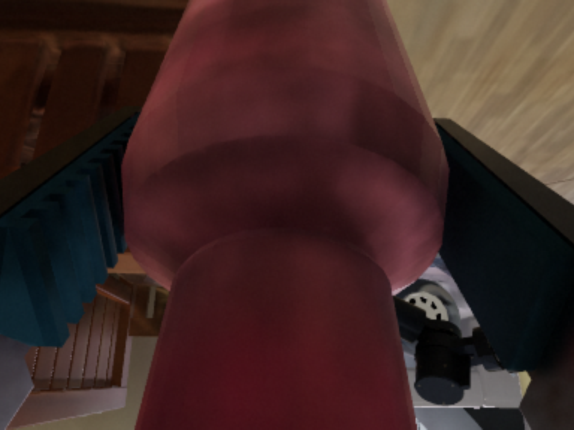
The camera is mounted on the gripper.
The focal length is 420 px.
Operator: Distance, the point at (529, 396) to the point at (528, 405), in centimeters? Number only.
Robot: 0.1
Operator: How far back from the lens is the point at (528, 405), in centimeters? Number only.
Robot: 4.8
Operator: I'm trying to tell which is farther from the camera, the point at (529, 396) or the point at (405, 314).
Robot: point at (405, 314)
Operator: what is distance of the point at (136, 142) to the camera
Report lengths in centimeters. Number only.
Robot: 5.7
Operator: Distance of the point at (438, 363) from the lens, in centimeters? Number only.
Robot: 59.1
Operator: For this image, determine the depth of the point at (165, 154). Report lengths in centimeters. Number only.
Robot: 5.0
